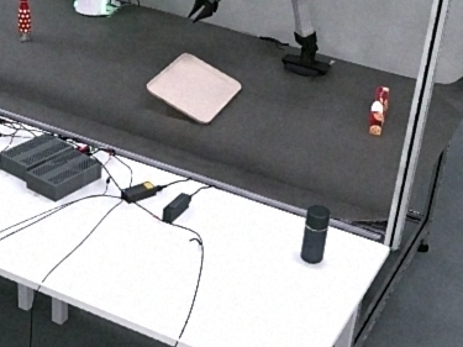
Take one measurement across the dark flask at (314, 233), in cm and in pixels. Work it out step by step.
True span ≈ 17.3 cm
Edge pixels: (310, 264), (319, 205)
Apparent span = √((319 − 310)² + (264 − 205)²) = 60 px
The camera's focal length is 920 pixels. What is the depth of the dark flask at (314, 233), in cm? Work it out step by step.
Depth = focal length × true span / apparent span = 920 × 17.3 / 60 = 265.3 cm
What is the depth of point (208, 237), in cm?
270.7
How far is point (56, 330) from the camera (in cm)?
339.0
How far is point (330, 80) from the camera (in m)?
3.733
